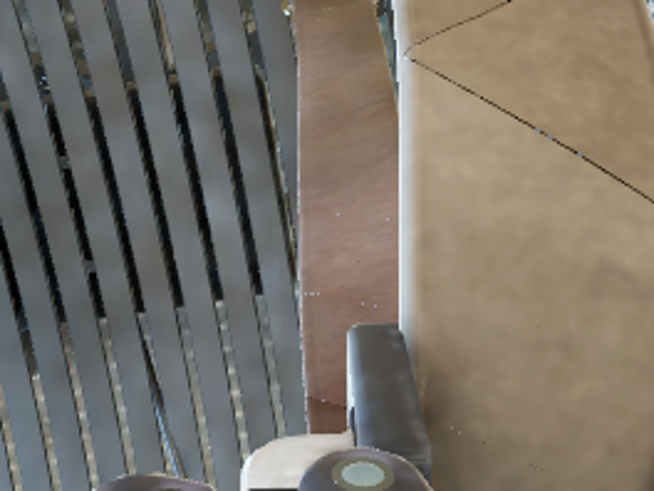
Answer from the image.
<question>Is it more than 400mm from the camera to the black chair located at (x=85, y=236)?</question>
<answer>yes</answer>
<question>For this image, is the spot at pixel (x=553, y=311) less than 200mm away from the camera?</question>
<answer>yes</answer>
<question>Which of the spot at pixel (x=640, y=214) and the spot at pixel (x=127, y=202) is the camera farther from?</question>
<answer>the spot at pixel (x=127, y=202)</answer>
